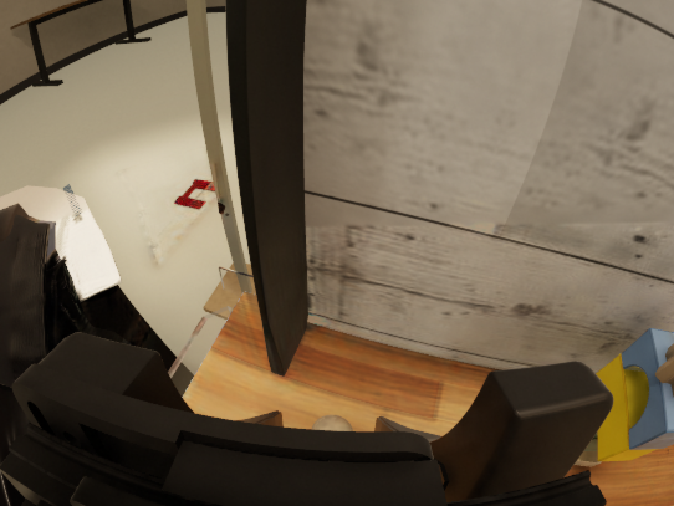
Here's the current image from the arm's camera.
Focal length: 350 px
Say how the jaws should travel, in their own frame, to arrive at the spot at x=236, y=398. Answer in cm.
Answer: Shift 6.4 cm to the left, 4.1 cm down and 4.9 cm forward.
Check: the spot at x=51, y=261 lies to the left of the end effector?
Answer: yes
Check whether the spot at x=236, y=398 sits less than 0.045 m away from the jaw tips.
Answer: no
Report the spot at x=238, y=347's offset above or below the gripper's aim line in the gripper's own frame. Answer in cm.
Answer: The up/down move of the end effector in its own frame that lines it up with the spot at x=238, y=347 is 2.4 cm down.
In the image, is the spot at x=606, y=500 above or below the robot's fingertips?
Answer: The spot at x=606, y=500 appears below the robot's fingertips in the image.
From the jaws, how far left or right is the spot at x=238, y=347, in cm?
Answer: About 6.9 cm to the left.
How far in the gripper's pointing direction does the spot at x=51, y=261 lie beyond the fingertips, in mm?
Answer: About 164 mm along the axis.
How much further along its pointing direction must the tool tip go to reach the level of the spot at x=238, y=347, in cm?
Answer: Looks like 8.4 cm.
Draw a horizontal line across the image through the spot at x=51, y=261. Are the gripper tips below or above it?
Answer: The gripper tips appear below the spot at x=51, y=261 in the image.
